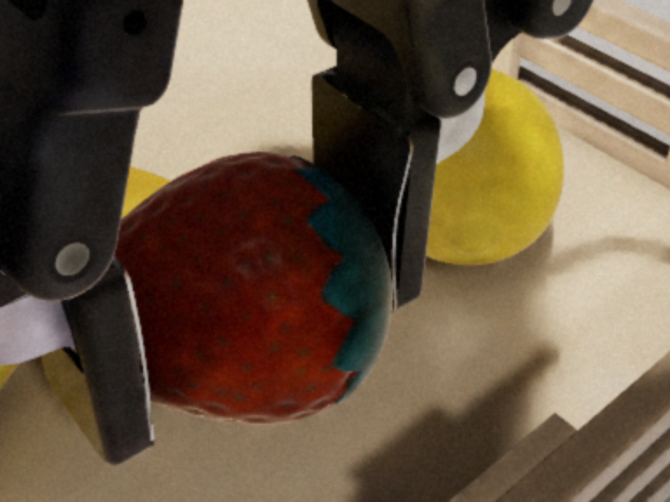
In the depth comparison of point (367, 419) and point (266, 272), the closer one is point (266, 272).
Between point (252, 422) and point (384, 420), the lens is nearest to point (252, 422).
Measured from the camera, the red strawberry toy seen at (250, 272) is 13.4 centimetres away.
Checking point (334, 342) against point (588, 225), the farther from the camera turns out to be point (588, 225).
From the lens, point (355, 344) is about 14.0 centimetres away.
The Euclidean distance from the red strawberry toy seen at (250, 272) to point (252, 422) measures 2.6 centimetres.
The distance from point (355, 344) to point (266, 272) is 1.7 centimetres.
